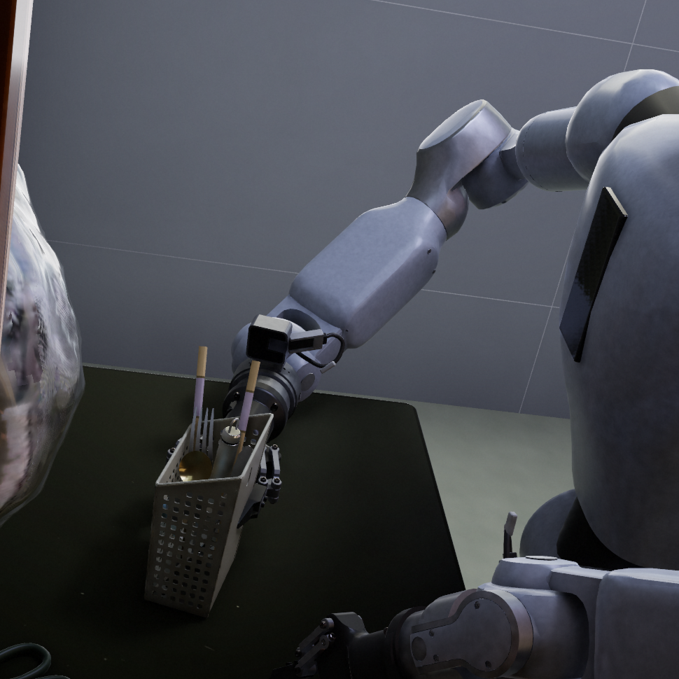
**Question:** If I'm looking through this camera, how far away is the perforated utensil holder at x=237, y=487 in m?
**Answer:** Approximately 1.25 metres.

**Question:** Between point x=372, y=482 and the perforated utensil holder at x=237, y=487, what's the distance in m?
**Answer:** Approximately 0.36 metres.

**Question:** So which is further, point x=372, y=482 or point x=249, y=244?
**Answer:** Point x=249, y=244.

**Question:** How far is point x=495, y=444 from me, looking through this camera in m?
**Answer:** Approximately 3.14 metres.

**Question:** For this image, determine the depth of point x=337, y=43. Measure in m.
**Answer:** Approximately 2.80 metres.

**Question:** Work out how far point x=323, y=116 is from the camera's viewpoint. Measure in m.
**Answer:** Approximately 2.87 metres.

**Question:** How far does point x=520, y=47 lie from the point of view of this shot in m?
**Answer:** Approximately 2.84 metres.

